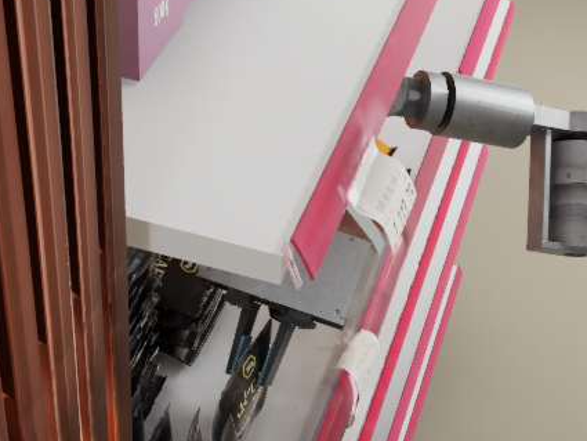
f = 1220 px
> Of the spot at pixel (343, 386) and the spot at pixel (224, 434), which sits deeper in the scene?
A: the spot at pixel (343, 386)
B: the spot at pixel (224, 434)
A
> In the actual world, the spot at pixel (343, 386) is how far from the spot at pixel (328, 281)?
A: 10.7 cm
B: 18.9 cm
B
> Please tell me the depth of the spot at pixel (328, 281) as seen from the camera.
A: 114.6 cm
B: 64.6 cm
C: 20.5 cm
D: 36.4 cm
A
> The spot at pixel (245, 426): more than 50 cm from the lens or not?
A: Yes
B: No
A
> Guess how far the spot at pixel (431, 322) is from the lens.
A: 76.3 cm
B: 246.8 cm
C: 137.2 cm
D: 42.4 cm
B
> Distance of the spot at pixel (431, 322) relative to the spot at pixel (241, 397)?
A: 247.3 cm
B: 76.5 cm
C: 42.5 cm
D: 137.5 cm
D
> i need the depth for the spot at pixel (241, 397)
A: 113.4 cm
B: 162.4 cm
C: 79.1 cm
A
> Depth to the spot at pixel (401, 108), please.
A: 72.3 cm
B: 111.2 cm
B
